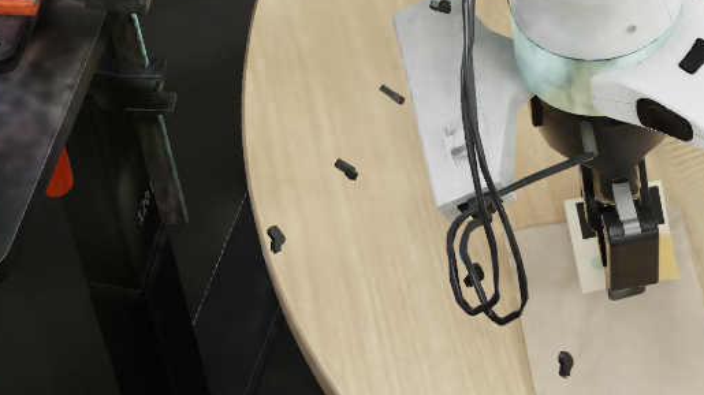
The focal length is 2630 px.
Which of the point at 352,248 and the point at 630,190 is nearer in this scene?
the point at 630,190

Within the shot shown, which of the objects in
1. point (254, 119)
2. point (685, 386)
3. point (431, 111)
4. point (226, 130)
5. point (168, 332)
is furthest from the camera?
point (226, 130)

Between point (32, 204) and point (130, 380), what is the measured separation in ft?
1.980

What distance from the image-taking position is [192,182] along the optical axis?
99.53 inches

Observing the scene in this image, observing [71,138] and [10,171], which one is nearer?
[10,171]

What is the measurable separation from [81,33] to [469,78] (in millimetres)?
463

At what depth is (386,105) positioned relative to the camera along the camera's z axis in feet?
5.331

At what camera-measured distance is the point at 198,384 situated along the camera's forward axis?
87.00 inches

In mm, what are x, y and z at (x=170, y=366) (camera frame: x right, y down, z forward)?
(-146, 136, 2114)

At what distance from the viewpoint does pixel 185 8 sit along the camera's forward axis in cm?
266.6

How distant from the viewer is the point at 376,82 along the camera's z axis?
5.371 feet

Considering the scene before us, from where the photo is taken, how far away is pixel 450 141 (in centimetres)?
133.8

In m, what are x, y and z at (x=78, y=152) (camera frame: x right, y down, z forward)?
(-0.195, -0.032, 1.882)

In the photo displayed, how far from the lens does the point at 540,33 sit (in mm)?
1306

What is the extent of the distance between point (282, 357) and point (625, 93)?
1116 millimetres

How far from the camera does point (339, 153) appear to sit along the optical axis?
1.606 metres

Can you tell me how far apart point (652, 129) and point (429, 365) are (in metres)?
0.246

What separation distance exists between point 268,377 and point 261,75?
30.31 inches

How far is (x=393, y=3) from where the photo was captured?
167.6 cm

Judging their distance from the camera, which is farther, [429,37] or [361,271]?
[361,271]

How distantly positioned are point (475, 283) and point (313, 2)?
0.462 meters

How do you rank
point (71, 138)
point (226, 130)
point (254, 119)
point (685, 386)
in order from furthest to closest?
point (226, 130) → point (71, 138) → point (254, 119) → point (685, 386)

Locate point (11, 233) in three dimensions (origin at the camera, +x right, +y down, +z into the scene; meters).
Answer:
(-0.197, 0.021, 1.521)
